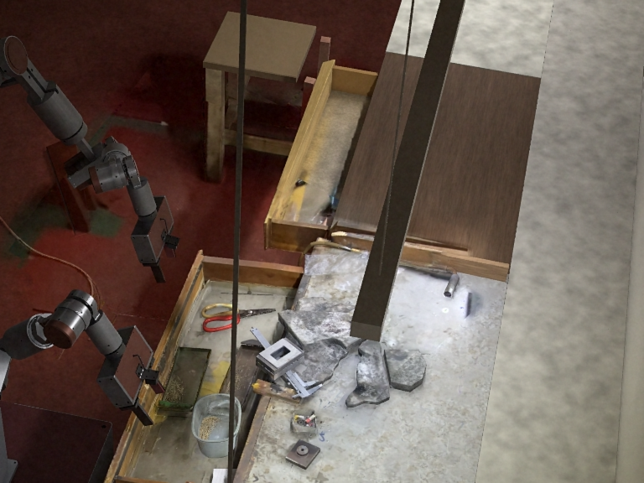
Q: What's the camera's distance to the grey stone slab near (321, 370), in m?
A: 3.24
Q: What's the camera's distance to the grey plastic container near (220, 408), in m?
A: 3.30
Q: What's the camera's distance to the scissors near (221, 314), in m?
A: 3.56
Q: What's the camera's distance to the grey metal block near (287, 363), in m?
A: 3.20
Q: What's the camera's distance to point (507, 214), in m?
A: 3.70
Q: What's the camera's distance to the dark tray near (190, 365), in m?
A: 3.43
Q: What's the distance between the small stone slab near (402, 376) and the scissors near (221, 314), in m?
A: 0.56
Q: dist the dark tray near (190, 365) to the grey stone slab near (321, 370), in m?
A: 0.37
